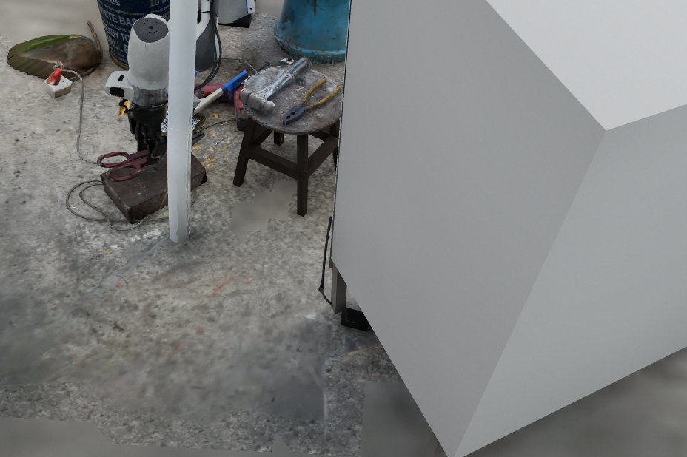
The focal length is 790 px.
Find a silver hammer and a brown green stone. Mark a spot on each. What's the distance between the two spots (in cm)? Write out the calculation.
Silver hammer: pixel (304, 63), depth ≈ 189.4 cm
Brown green stone: pixel (64, 47), depth ≈ 209.2 cm
Offset in the image plane ≈ 68.1 cm
Depth offset = 209.2 - 189.4 = 19.8 cm
Distance = √(offset in the image plane² + depth offset²) = √(68.1² + 19.8²) = 70.9 cm
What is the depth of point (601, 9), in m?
0.866
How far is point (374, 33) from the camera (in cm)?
112.0
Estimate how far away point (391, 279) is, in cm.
139.0
